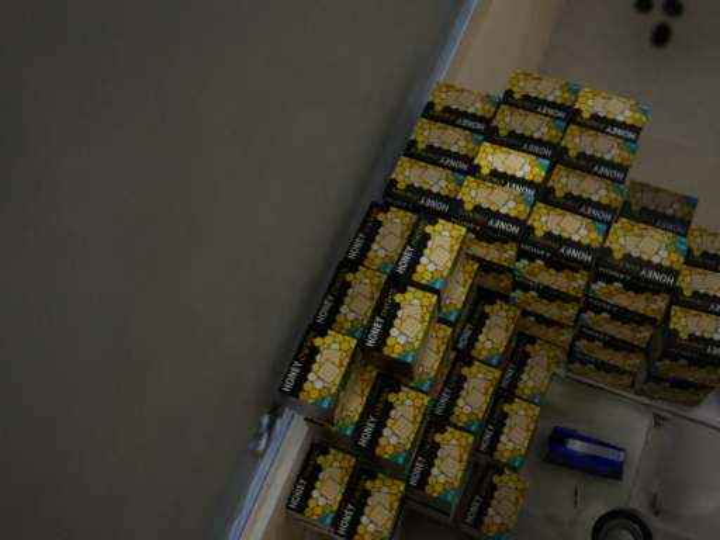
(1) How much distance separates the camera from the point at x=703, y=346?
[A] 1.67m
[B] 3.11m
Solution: [A]
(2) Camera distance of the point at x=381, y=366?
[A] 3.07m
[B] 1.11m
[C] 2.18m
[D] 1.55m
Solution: [D]
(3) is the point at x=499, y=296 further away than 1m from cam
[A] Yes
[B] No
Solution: [A]
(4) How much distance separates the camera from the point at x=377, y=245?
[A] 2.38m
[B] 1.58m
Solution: [B]
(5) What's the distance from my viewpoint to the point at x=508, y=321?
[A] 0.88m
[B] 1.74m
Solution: [B]
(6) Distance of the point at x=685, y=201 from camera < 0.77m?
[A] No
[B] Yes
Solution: [A]
